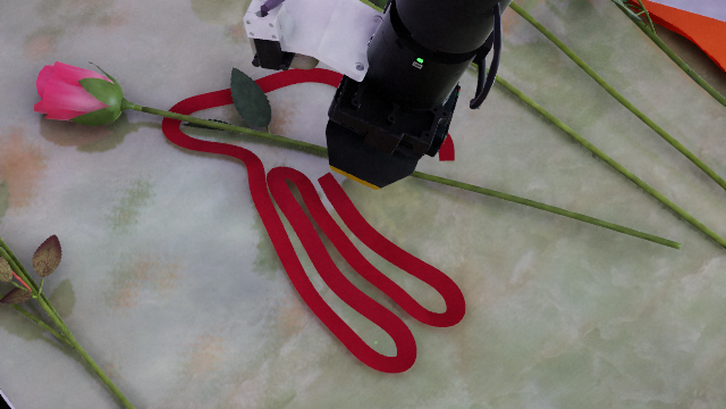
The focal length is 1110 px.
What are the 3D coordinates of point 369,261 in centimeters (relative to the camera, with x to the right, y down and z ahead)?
(0.4, 3.7, 71.1)

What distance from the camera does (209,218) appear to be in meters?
0.722

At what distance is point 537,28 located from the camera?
31.96 inches

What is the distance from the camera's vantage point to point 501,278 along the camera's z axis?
2.332 feet

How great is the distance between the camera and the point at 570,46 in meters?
0.829

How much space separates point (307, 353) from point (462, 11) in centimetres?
22.8

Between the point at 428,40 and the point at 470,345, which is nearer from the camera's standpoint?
the point at 428,40

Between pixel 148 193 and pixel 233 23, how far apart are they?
0.162 metres

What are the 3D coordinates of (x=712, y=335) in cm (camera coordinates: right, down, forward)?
(21.9, 8.2, 69.7)

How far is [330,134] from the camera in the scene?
2.219ft

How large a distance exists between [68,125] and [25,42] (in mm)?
84

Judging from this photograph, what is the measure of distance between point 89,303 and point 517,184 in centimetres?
29.2

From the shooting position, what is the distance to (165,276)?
27.38 inches

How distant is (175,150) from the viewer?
2.464 feet

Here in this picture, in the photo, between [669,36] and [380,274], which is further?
[669,36]

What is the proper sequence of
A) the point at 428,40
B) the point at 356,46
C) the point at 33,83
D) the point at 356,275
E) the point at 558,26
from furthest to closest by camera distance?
the point at 558,26, the point at 33,83, the point at 356,275, the point at 356,46, the point at 428,40

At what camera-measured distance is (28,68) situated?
78.3 cm
